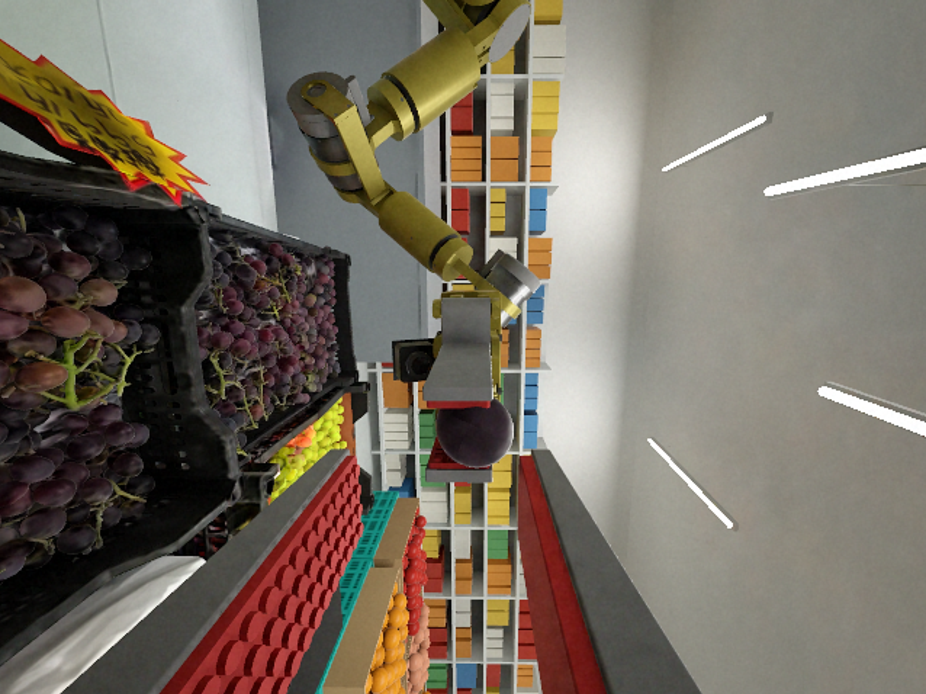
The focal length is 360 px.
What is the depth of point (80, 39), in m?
1.041
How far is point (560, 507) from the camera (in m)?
0.063
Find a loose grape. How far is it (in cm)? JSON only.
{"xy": [475, 439], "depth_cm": 11.5}
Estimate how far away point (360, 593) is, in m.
1.455
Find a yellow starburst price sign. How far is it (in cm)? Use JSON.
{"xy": [90, 134], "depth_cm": 32.3}
